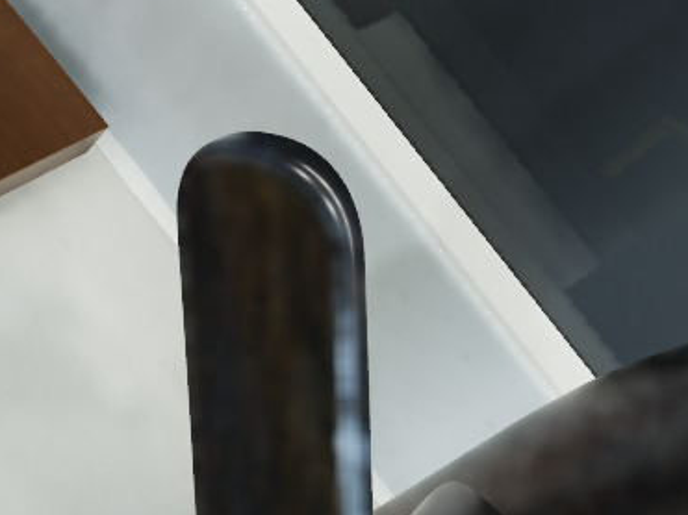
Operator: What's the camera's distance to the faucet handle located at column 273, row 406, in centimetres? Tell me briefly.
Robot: Roughly 13.2 cm.
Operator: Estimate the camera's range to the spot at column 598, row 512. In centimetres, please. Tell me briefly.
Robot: That's 18.6 cm.
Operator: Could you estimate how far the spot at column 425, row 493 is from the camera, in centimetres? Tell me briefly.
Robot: The depth is 21.8 cm.
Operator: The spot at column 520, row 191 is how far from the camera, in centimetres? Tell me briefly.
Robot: 27.2 cm from the camera.
